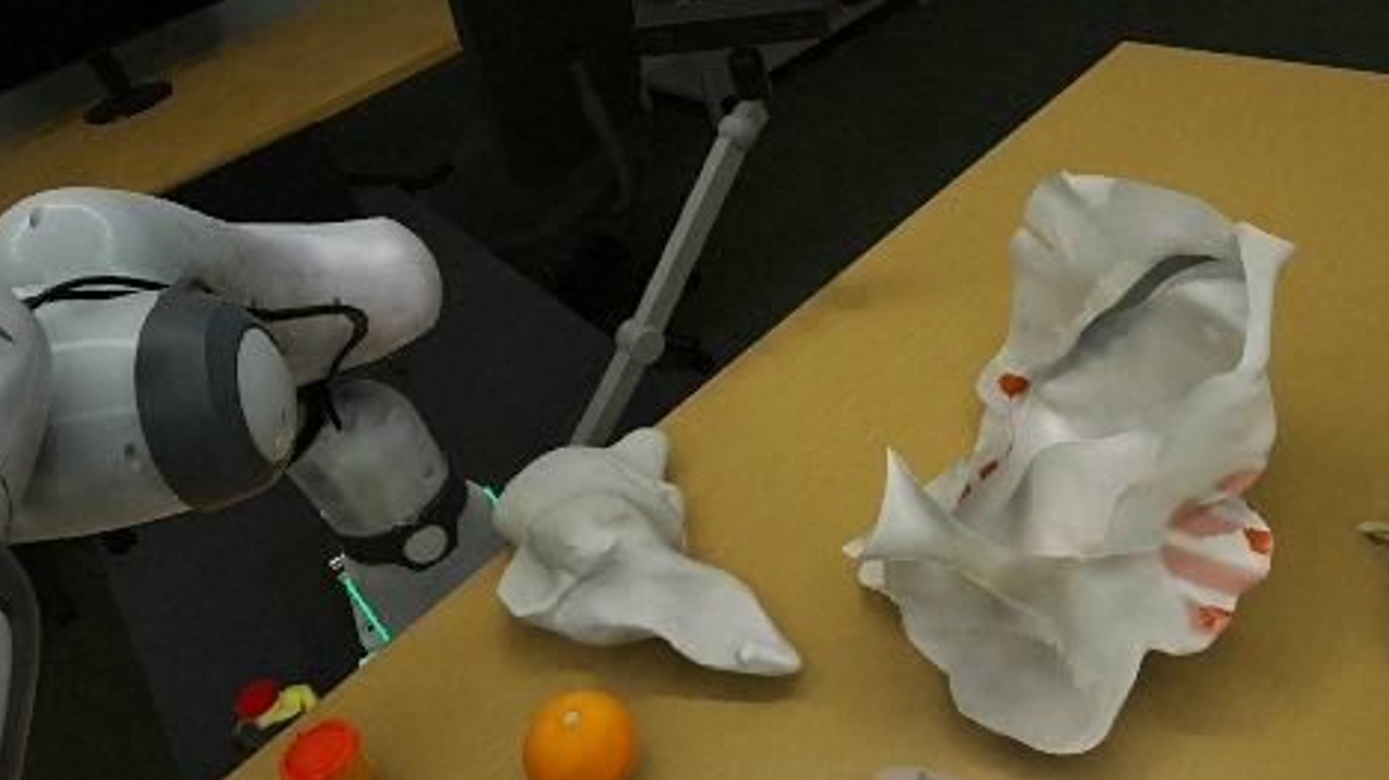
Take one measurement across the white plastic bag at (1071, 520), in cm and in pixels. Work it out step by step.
Real size: about 36.4 cm
Edge pixels: (962, 714), (1240, 222)
Apparent size = sqrt((1240 - 962)^2 + (714 - 222)^2) = 565 px
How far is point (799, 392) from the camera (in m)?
1.018
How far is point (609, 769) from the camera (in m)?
0.701
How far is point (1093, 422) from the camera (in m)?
0.889
